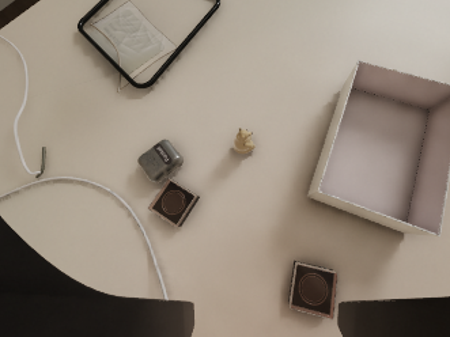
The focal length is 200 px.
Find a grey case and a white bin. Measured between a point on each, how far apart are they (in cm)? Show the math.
Grey case: at (169, 155), depth ≈ 25.0 cm
White bin: at (404, 120), depth ≈ 26.3 cm
Difference across the image ≈ 30.1 cm
Depth difference = 26.3 - 25.0 = 1.3 cm
Total distance = √(difference across the image² + depth difference²) = √(30.1² + 1.3²) = 30.1 cm
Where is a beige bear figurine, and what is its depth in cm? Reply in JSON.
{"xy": [245, 136], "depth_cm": 22.9}
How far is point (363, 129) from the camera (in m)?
0.262
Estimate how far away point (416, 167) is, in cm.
24.6
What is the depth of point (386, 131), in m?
0.260
